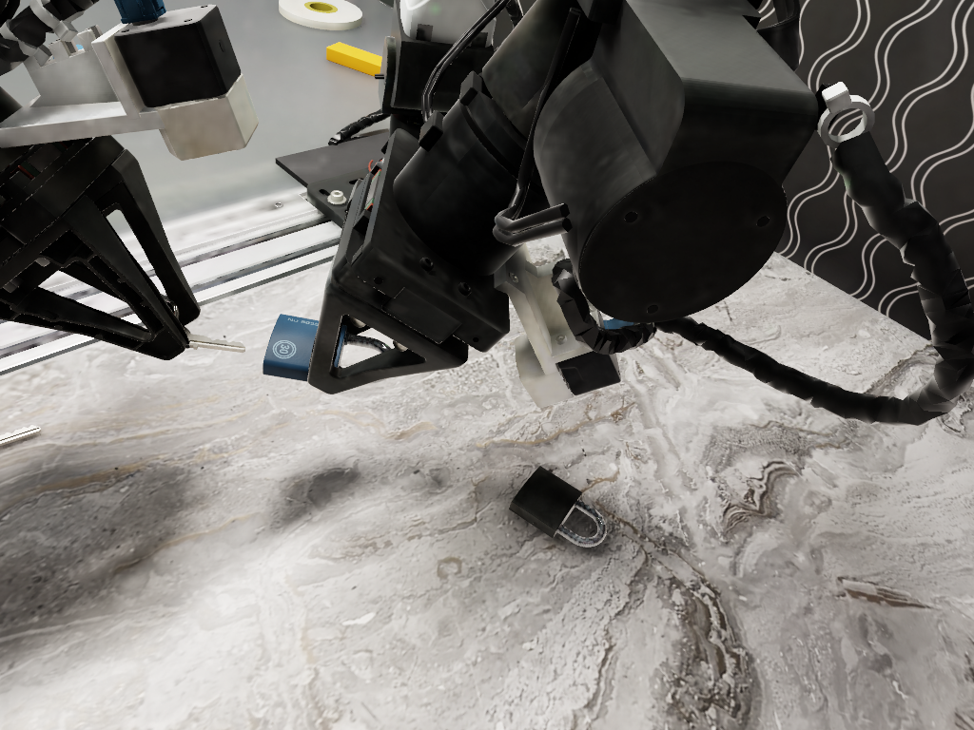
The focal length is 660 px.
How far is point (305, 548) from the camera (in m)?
0.330
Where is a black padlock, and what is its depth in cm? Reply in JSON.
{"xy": [538, 501], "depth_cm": 36.0}
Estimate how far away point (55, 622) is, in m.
0.285
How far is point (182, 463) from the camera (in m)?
0.353
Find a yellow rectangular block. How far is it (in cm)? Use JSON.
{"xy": [364, 61], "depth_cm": 75.0}
